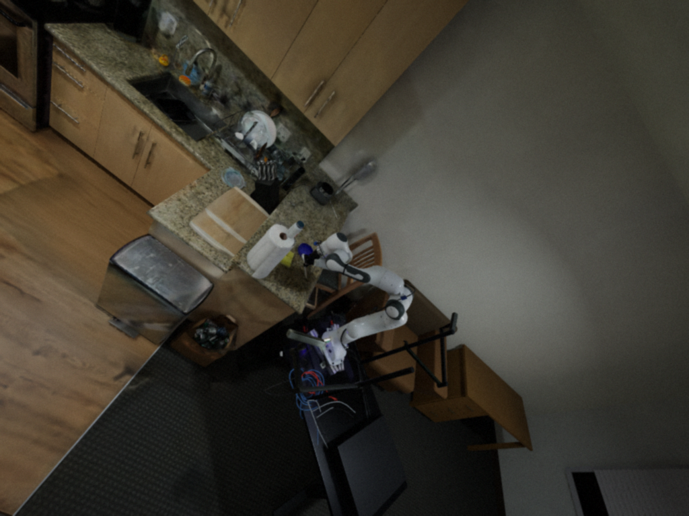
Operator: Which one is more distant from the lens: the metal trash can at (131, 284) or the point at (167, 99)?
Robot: the point at (167, 99)
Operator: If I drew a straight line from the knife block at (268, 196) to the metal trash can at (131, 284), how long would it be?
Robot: 93 centimetres
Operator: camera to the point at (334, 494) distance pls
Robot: 155 centimetres
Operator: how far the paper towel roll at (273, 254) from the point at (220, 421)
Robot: 135 centimetres
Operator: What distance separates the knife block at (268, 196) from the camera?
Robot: 194 centimetres
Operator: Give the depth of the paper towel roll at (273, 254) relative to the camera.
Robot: 148 centimetres
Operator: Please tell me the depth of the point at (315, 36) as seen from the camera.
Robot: 158 centimetres
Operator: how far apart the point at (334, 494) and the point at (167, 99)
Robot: 274 centimetres
